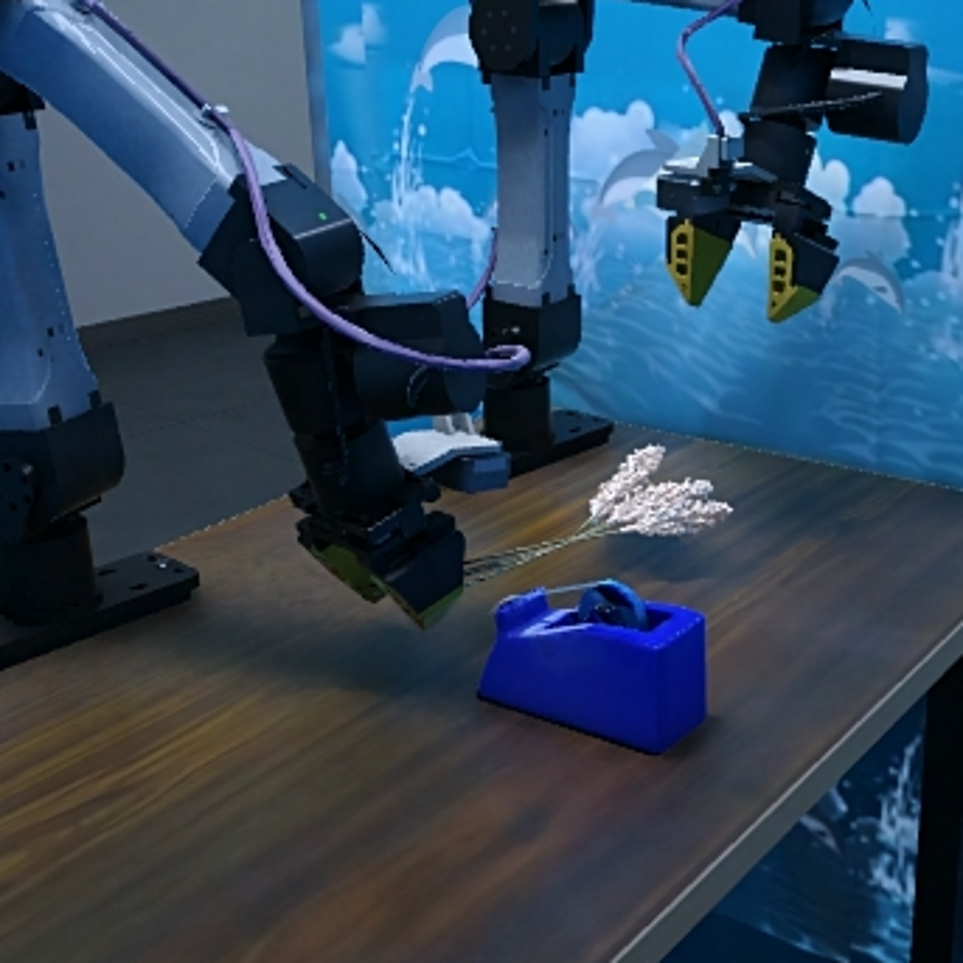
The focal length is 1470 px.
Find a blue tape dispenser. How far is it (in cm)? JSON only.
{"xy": [546, 680], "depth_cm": 89.7}
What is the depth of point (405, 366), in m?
0.843
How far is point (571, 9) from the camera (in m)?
1.219
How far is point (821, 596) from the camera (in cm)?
108.0
